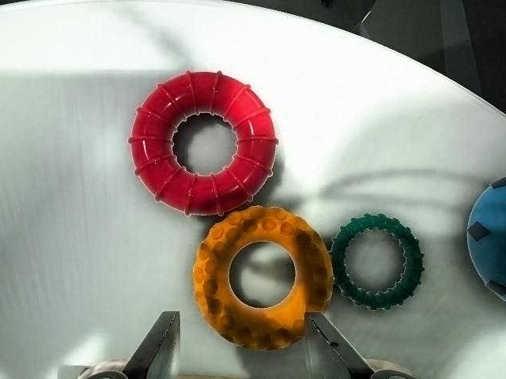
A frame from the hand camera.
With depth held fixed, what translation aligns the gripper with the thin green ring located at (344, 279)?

right by 69 millimetres; up by 4 millimetres

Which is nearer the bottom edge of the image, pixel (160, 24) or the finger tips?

the finger tips

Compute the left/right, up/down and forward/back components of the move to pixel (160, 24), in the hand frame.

left by 56 millimetres; up by 185 millimetres; forward by 63 millimetres

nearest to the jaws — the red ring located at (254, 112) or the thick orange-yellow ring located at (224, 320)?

the thick orange-yellow ring

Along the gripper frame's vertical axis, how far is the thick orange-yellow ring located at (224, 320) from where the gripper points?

down by 16 millimetres

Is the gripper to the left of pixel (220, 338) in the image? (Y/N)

N

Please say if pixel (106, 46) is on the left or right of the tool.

left

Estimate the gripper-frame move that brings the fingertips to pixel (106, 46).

left by 94 millimetres; up by 167 millimetres; forward by 62 millimetres

